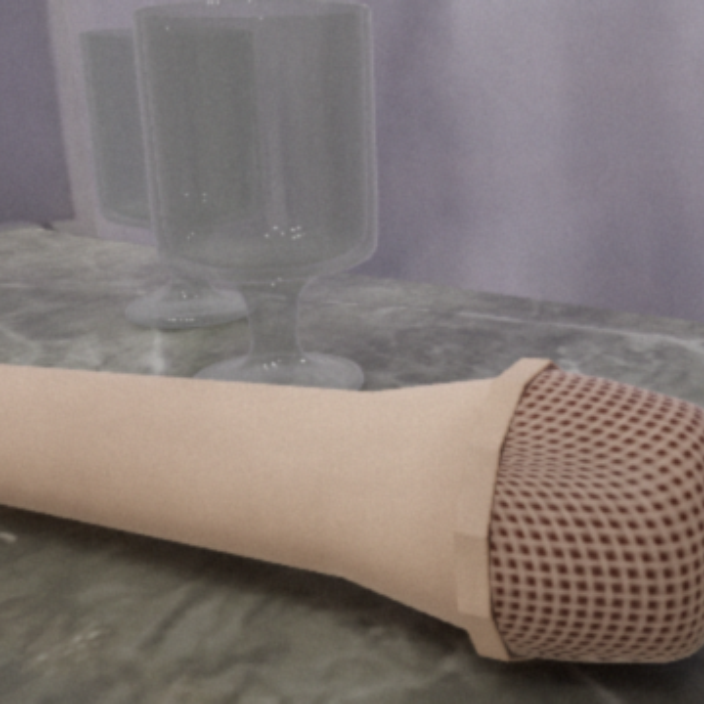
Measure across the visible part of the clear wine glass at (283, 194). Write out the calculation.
Real size ≈ 6.5 cm
Opposite edges: (148, 199), (377, 192)
Size in pixels = √((377 - 148)² + (199 - 192)²) = 229 px
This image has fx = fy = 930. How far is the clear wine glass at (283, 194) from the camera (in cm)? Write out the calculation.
Distance = focal length × real size / size in pixels = 930 × 6.5 / 229 = 26.4 cm
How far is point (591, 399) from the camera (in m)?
0.140
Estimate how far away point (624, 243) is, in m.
0.456
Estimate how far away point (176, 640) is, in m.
0.165
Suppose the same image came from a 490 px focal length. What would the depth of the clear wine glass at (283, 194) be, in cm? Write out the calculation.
Distance = focal length × real size / size in pixels = 490 × 6.5 / 229 = 13.9 cm
